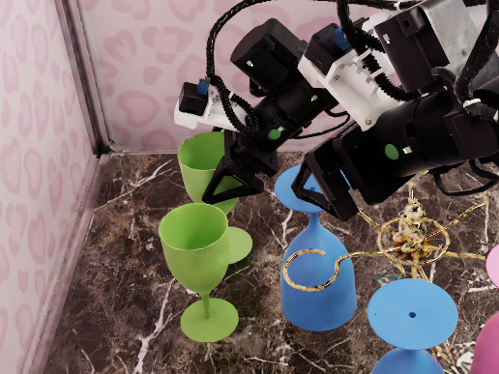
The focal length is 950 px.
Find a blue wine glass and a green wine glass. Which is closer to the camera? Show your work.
Blue wine glass: at (404, 308), depth ~ 81.1 cm
Green wine glass: at (205, 322), depth ~ 121.6 cm
Compare the depths: 81.1 < 121.6
Closer: blue wine glass
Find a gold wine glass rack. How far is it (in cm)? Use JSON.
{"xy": [410, 243], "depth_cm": 88.4}
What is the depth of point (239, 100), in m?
1.166
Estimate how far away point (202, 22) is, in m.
1.449
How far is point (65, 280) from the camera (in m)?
1.331
